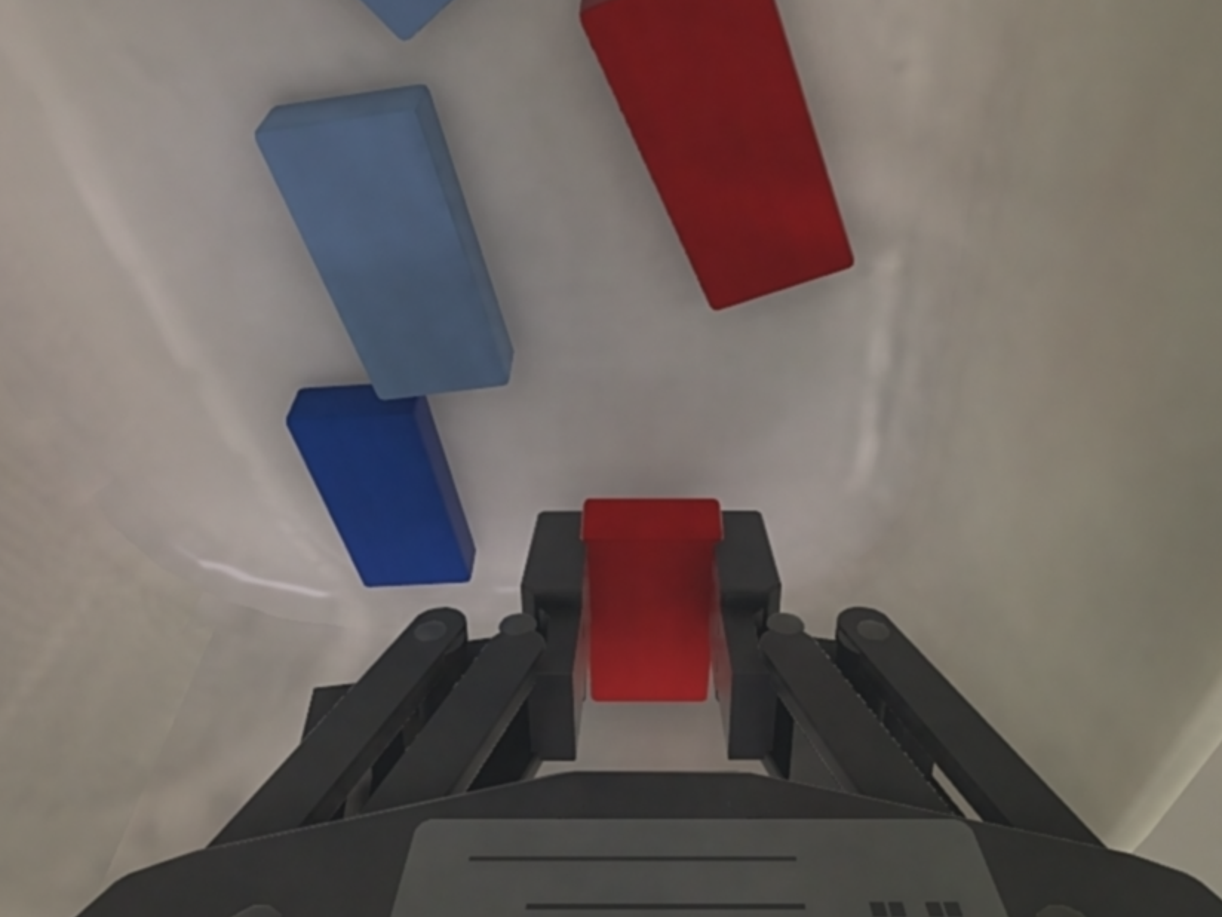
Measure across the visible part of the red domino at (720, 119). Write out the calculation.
True size ≈ 1.9 cm
Edges: (637, 147), (803, 92)
Apparent size = √((803 − 637)² + (147 − 92)²) = 175 px
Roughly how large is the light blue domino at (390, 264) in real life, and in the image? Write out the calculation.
True size ≈ 4.3 cm
Edges: (336, 96), (433, 394)
Apparent size = √((433 − 336)² + (394 − 96)²) = 313 px
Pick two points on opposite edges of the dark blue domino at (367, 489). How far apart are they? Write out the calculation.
True size ≈ 2.1 cm
Edges: (324, 504), (448, 464)
Apparent size = √((448 − 324)² + (504 − 464)²) = 130 px
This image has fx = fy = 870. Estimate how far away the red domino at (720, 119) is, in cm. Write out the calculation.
Distance from the camera = focal length × true size ÷ apparent size = 870 × 1.9 ÷ 175 = 9.4 cm
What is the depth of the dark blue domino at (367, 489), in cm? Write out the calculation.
Distance from the camera = focal length × true size ÷ apparent size = 870 × 2.1 ÷ 130 = 14.1 cm
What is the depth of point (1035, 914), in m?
0.065
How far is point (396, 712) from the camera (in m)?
0.091
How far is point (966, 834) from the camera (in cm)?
7.1
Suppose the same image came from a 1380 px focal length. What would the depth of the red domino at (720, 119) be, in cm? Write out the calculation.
Distance from the camera = focal length × true size ÷ apparent size = 1380 × 1.9 ÷ 175 = 15.0 cm
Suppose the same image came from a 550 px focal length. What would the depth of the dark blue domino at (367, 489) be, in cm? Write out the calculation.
Distance from the camera = focal length × true size ÷ apparent size = 550 × 2.1 ÷ 130 = 8.9 cm
